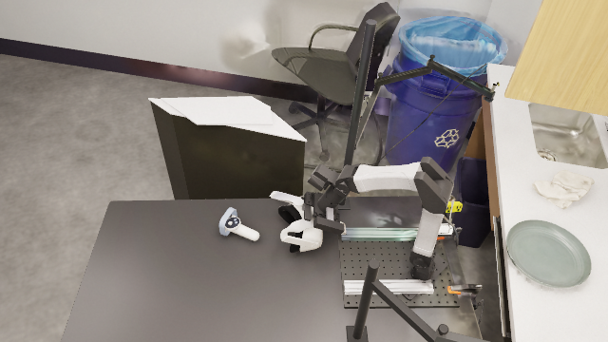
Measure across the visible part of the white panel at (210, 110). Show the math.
Actual size ≈ 41.9 cm
Edge pixels: (176, 110), (270, 110)
Size in the image = 270 - 176 = 94 px
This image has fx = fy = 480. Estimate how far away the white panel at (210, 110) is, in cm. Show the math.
Distance from the camera = focal length · actual size / size in the image = 480 · 41.9 / 94 = 214.0 cm
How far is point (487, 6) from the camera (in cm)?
266.5
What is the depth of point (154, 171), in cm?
288.7
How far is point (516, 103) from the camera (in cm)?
204.7
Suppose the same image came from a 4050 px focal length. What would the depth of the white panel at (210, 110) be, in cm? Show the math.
Distance from the camera = focal length · actual size / size in the image = 4050 · 41.9 / 94 = 1805.3 cm
